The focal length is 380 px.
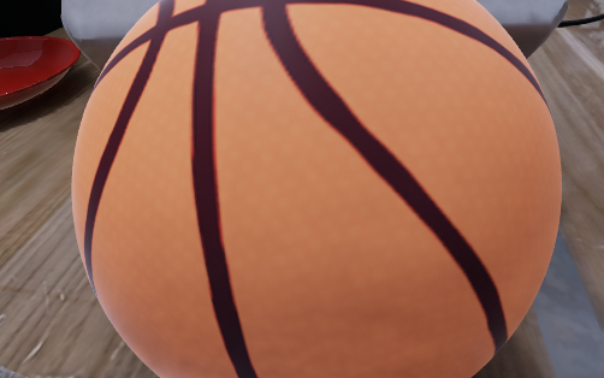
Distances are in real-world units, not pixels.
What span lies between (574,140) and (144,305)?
0.888ft

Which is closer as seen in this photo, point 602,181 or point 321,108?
point 321,108

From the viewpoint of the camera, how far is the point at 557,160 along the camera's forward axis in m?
0.07

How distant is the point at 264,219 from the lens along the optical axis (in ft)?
0.17

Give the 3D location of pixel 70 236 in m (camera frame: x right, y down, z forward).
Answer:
(-0.113, 0.023, 0.180)

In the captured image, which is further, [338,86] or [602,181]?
[602,181]

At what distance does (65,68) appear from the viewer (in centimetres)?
30.2

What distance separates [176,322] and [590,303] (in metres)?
0.16

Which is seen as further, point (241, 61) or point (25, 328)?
point (25, 328)

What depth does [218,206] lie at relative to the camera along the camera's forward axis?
52 millimetres

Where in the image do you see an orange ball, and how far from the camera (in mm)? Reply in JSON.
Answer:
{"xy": [289, 107], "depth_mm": 53}

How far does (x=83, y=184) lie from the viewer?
67 mm

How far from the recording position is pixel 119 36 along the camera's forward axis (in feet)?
0.51

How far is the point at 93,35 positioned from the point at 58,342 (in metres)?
0.12

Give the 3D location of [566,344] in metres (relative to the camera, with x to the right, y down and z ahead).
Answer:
(0.092, 0.055, 0.135)

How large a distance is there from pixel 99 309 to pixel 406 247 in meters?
0.14

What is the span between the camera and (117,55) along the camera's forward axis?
71mm

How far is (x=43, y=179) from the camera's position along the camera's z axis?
0.718ft
